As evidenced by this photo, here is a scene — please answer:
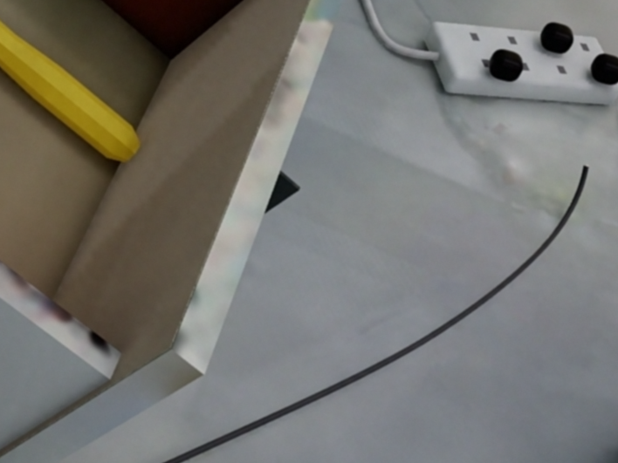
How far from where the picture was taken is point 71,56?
725 mm

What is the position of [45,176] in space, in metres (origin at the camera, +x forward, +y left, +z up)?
(0.678, 0.122, 0.026)

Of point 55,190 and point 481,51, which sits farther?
point 481,51

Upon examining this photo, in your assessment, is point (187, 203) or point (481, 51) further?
point (481, 51)

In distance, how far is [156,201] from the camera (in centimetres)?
62.2

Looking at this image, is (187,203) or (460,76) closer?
(187,203)

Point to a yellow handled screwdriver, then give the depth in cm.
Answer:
(49, 87), 68.4 cm

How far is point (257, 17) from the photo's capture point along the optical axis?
2.278 feet

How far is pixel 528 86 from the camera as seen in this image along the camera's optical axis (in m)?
1.527

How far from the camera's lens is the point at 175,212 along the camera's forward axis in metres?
0.591

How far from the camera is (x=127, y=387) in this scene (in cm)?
51.2

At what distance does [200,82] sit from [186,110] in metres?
0.021

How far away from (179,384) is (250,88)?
6.55 inches

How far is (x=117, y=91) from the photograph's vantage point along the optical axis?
2.418 feet

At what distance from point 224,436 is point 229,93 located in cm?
52.5

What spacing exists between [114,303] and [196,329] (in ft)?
0.257

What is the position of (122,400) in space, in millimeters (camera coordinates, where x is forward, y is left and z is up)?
(518, 66, -60)

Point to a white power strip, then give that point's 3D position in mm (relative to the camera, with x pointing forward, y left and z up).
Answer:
(465, 55), at (1513, -163, 183)

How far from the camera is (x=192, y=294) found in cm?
51.2
